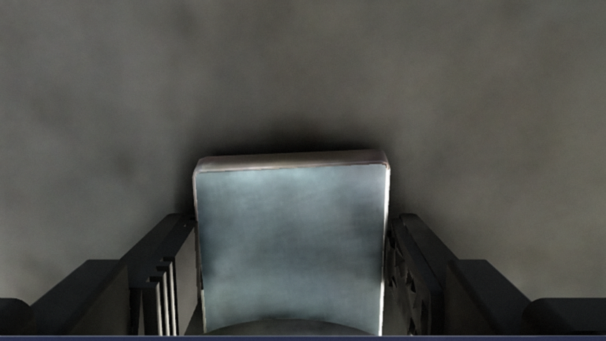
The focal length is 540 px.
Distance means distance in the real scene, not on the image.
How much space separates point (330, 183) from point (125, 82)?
0.044 metres

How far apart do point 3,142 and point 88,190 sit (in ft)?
0.062

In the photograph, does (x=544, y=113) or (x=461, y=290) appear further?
(x=544, y=113)

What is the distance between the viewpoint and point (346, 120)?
0.107 m

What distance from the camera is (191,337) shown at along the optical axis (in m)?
0.034

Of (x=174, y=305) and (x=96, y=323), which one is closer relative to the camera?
(x=96, y=323)

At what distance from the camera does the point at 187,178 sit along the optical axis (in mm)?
112

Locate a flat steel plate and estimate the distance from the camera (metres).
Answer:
[332, 200], 0.106 metres

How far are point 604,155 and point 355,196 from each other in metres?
0.053

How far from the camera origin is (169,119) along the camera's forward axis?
107mm

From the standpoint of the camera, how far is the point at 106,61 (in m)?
0.103

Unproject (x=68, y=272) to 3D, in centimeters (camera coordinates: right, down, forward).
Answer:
(-5.3, 2.3, 12.1)

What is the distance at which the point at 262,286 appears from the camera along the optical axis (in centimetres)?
11.4

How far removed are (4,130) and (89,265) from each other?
51 mm

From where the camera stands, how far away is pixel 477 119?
0.352 ft

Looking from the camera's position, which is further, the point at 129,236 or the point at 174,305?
the point at 129,236

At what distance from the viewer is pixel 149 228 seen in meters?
0.117

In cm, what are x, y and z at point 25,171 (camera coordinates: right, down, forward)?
(-5.8, 0.0, 11.2)
